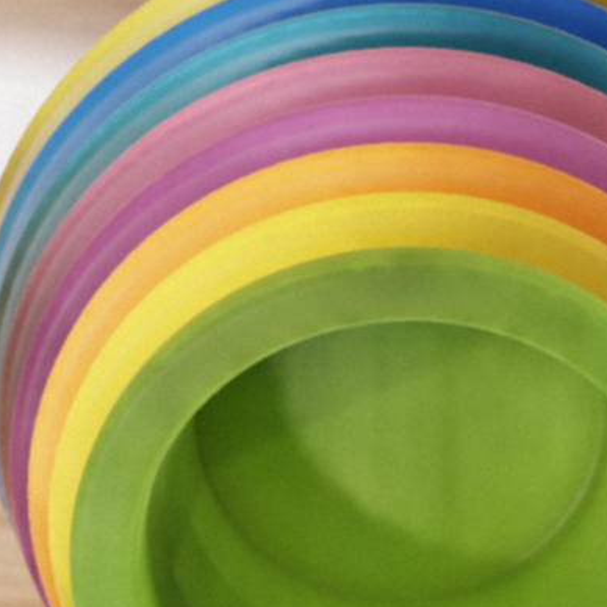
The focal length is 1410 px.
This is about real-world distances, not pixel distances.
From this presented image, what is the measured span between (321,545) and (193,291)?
42 millimetres

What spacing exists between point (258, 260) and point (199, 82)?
22 mm

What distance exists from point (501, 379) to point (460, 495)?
1.2cm

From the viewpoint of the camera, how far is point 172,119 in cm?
11.3

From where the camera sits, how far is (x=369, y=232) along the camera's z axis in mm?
100

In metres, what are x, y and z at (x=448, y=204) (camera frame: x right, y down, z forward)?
(0.010, -0.007, 0.099)

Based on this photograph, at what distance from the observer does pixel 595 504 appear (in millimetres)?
129

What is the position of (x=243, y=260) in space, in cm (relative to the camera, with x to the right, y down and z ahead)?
(-0.4, -0.3, 10.1)

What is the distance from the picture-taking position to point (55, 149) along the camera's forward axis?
12.5 cm

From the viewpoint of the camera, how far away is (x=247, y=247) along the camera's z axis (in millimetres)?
100

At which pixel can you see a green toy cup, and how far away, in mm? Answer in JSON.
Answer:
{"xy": [341, 579], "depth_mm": 136}

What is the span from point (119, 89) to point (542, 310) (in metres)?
0.046

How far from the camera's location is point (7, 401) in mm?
121

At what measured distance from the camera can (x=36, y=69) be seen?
0.177 m

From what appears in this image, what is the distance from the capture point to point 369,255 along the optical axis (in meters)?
0.097
